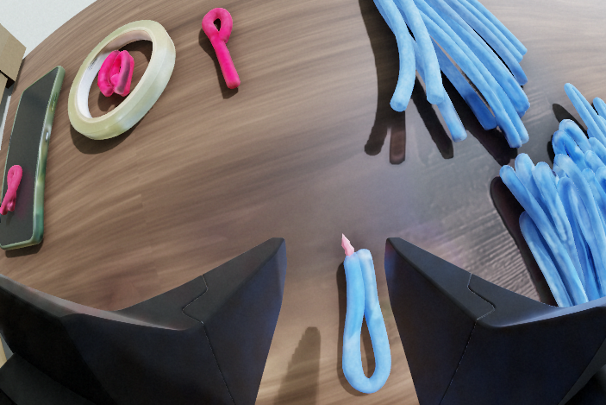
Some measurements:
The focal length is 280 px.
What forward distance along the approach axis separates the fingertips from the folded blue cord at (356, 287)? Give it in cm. 2.7 centimetres
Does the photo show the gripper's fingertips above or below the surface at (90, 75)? below
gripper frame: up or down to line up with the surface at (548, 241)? down
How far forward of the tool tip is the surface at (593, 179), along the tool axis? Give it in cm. 3.4 centimetres
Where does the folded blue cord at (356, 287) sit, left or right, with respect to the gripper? right
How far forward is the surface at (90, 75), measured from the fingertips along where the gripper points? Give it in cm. 9.8 centimetres
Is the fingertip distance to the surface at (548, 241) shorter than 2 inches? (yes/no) no
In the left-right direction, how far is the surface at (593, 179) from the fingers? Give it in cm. right 15.4 centimetres
